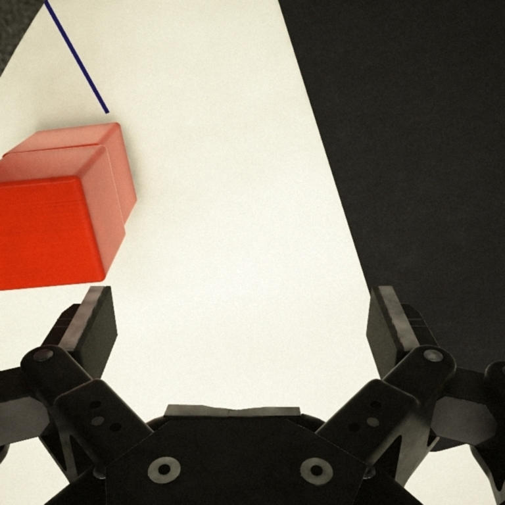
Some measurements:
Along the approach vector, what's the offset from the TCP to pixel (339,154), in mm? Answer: About 127 mm.
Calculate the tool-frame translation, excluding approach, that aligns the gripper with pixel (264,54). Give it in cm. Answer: It's 1.0 cm to the right and 6.8 cm up.
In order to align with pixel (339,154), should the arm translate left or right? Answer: Hmm, right.
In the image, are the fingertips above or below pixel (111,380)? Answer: In the image, the fingertips are above pixel (111,380).
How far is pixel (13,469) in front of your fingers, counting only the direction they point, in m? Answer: Something like 0.127 m.
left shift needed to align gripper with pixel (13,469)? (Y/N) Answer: Y.
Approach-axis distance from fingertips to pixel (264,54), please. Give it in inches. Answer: 5.0 in.
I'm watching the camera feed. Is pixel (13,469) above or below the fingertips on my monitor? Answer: Pixel (13,469) appears below the fingertips in the frame.
